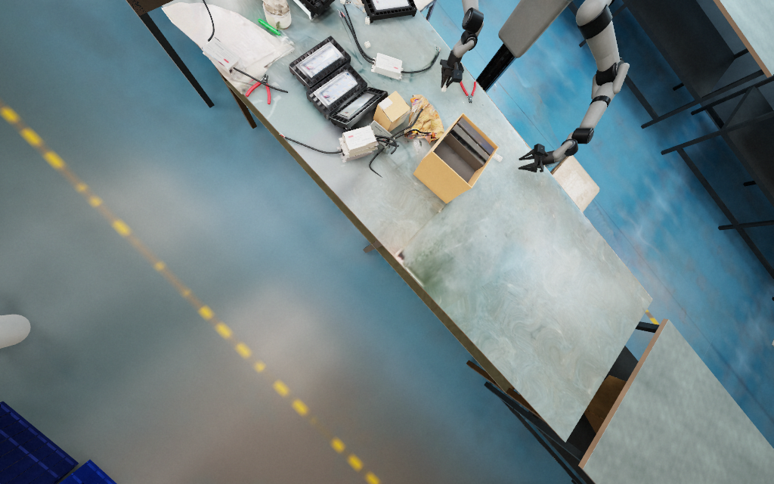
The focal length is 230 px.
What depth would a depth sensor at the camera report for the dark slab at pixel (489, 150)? The z-distance from the camera to the dark slab at pixel (489, 150) is 963mm.
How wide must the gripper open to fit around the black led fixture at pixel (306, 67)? Measured across, the black led fixture at pixel (306, 67) comes to 142mm.
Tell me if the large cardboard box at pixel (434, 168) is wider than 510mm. Nope.
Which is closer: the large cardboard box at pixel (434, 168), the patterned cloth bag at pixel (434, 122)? Of the patterned cloth bag at pixel (434, 122) and the large cardboard box at pixel (434, 168), the one nearer the lens is the large cardboard box.
